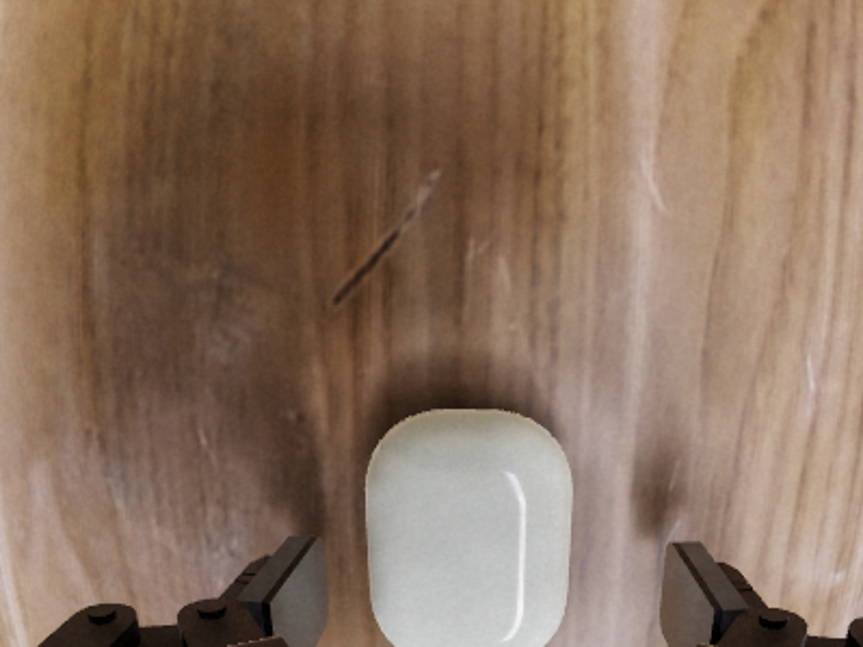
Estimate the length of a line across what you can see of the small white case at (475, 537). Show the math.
Actual span ≈ 4.4 cm
Opposite edges: (368, 537), (571, 537)
Apparent span = 571 - 368 = 203 px
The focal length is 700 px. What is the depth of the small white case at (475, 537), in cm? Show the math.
Depth = focal length × actual span / apparent span = 700 × 4.4 / 203 = 15.2 cm
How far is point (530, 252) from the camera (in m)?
0.153
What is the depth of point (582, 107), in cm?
14.7
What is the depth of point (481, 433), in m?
0.142
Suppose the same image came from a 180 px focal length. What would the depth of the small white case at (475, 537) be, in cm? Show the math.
Depth = focal length × actual span / apparent span = 180 × 4.4 / 203 = 3.9 cm
